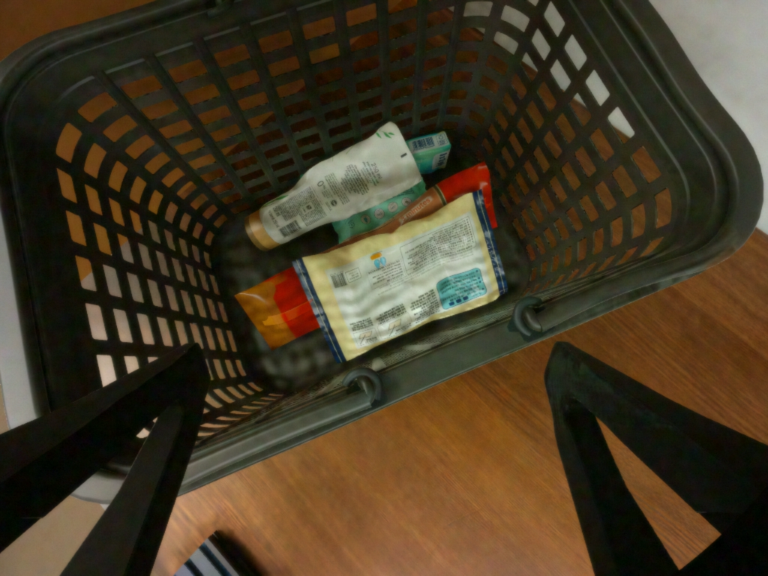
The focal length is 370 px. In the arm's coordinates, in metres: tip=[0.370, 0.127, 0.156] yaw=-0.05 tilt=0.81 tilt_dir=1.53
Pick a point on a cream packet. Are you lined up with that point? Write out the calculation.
Cream packet: at (355, 295)
Spot straight below the gripper: (382, 370)
Error right in the image ≈ -0.029 m
Error up in the image ≈ 0.080 m
Image right, in the arm's axes = (cos(yaw), sin(yaw)) = (cos(-0.05), sin(-0.05)) = (0.999, -0.050)
Image up, in the arm's axes = (-sin(yaw), cos(yaw)) = (0.050, 0.999)
Move = error right × image right + error up × image up = -0.029 × (0.999, -0.050) + 0.080 × (0.050, 0.999) = (-0.025, 0.081) m
New position = tip + move = (0.370, 0.127) + (-0.025, 0.081) = (0.345, 0.208) m
Distance to move = √((-0.025)² + 0.081²) = 0.085 m
Lined up (within 0.02 m)? 0.085 ≥ 0.02, so no
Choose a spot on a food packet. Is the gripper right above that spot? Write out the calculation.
Food packet: at (262, 303)
Spot straight below the gripper: (382, 370)
Error right in the image ≈ -0.123 m
Error up in the image ≈ 0.070 m
Image right, in the arm's axes = (cos(yaw), sin(yaw)) = (cos(-0.05), sin(-0.05)) = (0.999, -0.050)
Image up, in the arm's axes = (-sin(yaw), cos(yaw)) = (0.050, 0.999)
Move = error right × image right + error up × image up = -0.123 × (0.999, -0.050) + 0.070 × (0.050, 0.999) = (-0.119, 0.076) m
New position = tip + move = (0.370, 0.127) + (-0.119, 0.076) = (0.251, 0.203) m
Distance to move = √((-0.119)² + 0.076²) = 0.141 m
Lined up (within 0.02 m)? 0.141 ≥ 0.02, so no
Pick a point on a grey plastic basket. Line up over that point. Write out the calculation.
Grey plastic basket: at (50, 77)
Spot straight below the gripper: (382, 370)
Error right in the image ≈ -0.223 m
Error up in the image ≈ 0.192 m
Image right, in the arm's axes = (cos(yaw), sin(yaw)) = (cos(-0.05), sin(-0.05)) = (0.999, -0.050)
Image up, in the arm's axes = (-sin(yaw), cos(yaw)) = (0.050, 0.999)
Move = error right × image right + error up × image up = -0.223 × (0.999, -0.050) + 0.192 × (0.050, 0.999) = (-0.213, 0.203) m
New position = tip + move = (0.370, 0.127) + (-0.213, 0.203) = (0.157, 0.330) m
Distance to move = √((-0.213)² + 0.203²) = 0.294 m
Already lined up (within 0.02 m)? 0.294 ≥ 0.02, so no
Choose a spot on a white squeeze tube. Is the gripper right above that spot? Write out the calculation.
White squeeze tube: at (374, 157)
Spot straight below the gripper: (382, 370)
Error right in the image ≈ -0.010 m
Error up in the image ≈ 0.230 m
Image right, in the arm's axes = (cos(yaw), sin(yaw)) = (cos(-0.05), sin(-0.05)) = (0.999, -0.050)
Image up, in the arm's axes = (-sin(yaw), cos(yaw)) = (0.050, 0.999)
Move = error right × image right + error up × image up = -0.010 × (0.999, -0.050) + 0.230 × (0.050, 0.999) = (0.002, 0.230) m
New position = tip + move = (0.370, 0.127) + (0.002, 0.230) = (0.372, 0.357) m
Distance to move = √(0.002² + 0.230²) = 0.230 m
Lined up (within 0.02 m)? 0.230 ≥ 0.02, so no
